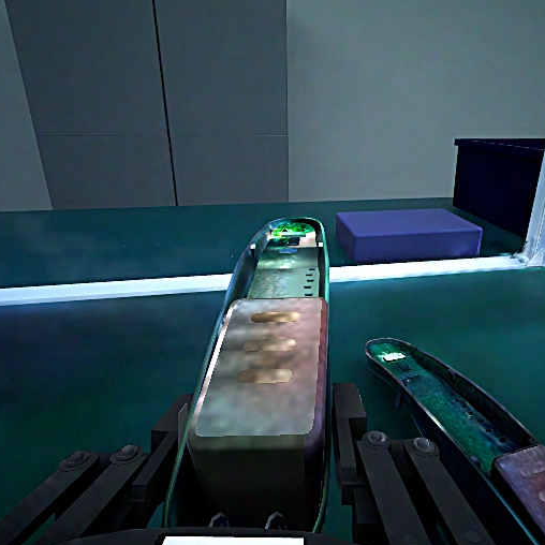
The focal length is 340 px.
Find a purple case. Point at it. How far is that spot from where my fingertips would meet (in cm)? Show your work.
Where the fingertips would meet: at (267, 414), depth ≈ 10.5 cm
Purple case: at (446, 234), depth ≈ 49.3 cm
Ahead = object depth - fingertip depth = 49.3 - 10.5 = 38.8 cm
Right of the fingertips ≈ 20.5 cm
Down from the fingertips ≈ -4.3 cm
Straight-line distance = sqrt(ahead^2 + right^2 + down^2) = sqrt(38.8^2 + 20.5^2 + (-4.3)^2) = 44.1 cm
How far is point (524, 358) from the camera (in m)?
0.303
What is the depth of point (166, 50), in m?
0.915
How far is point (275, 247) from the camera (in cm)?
21.0
